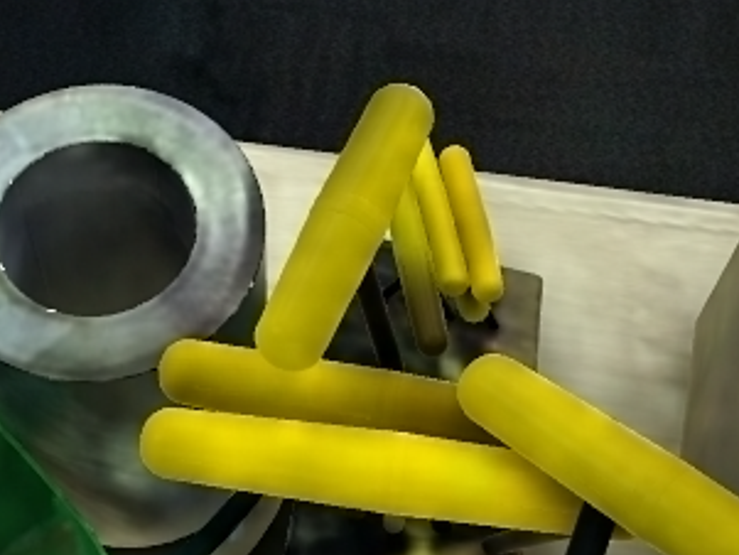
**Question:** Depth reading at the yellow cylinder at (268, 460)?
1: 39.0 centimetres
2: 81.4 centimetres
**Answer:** 1

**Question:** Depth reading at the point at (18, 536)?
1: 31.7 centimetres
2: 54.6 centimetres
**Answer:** 2

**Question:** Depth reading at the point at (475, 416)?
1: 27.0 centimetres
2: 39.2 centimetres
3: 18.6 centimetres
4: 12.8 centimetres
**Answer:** 2

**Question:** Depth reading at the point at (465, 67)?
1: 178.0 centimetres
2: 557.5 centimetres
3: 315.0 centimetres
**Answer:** 1

